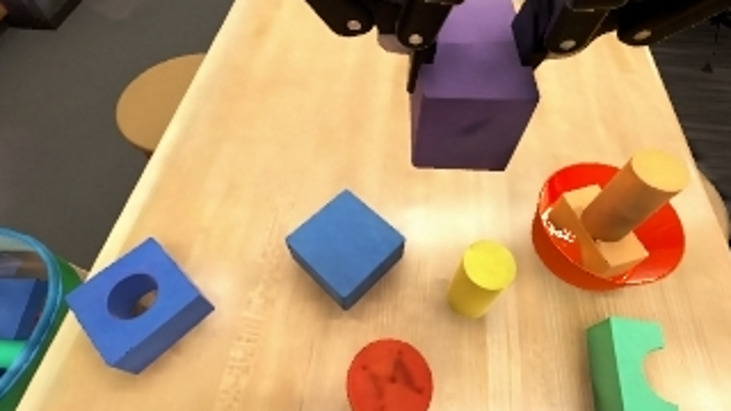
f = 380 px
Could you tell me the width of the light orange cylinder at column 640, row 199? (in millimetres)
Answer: 37
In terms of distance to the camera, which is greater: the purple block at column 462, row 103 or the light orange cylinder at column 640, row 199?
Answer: light orange cylinder
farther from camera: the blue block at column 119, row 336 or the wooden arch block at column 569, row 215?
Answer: wooden arch block
